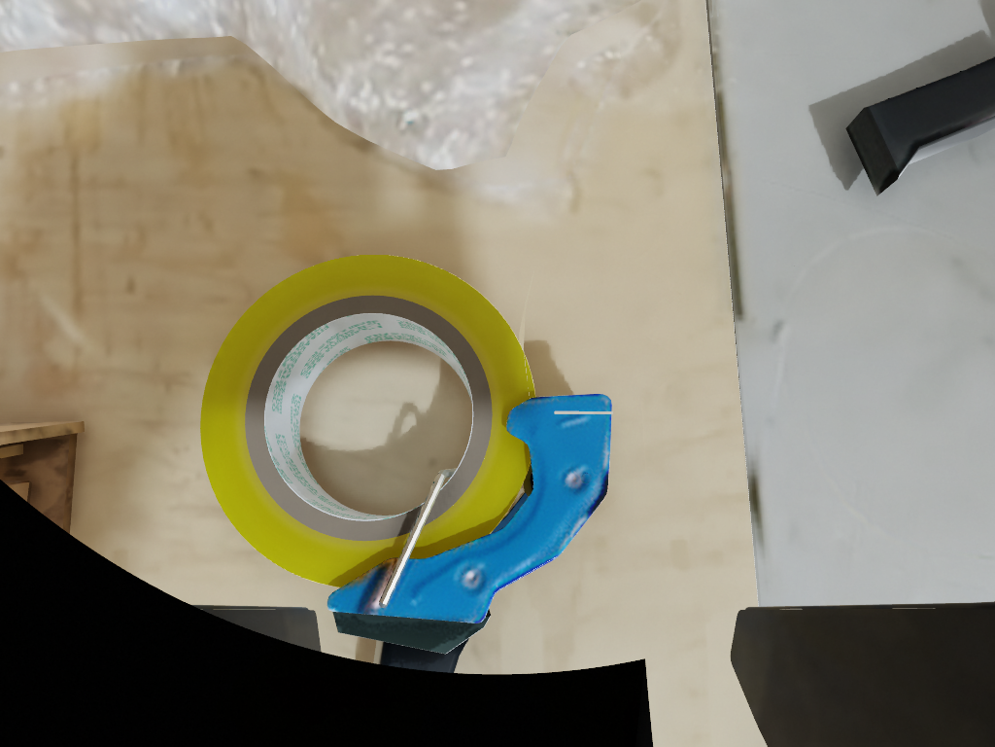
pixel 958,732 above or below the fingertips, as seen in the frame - below
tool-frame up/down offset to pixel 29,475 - down: 6 centimetres
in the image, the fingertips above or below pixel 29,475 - below
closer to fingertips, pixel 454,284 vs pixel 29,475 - pixel 454,284
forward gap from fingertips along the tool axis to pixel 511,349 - 14 centimetres
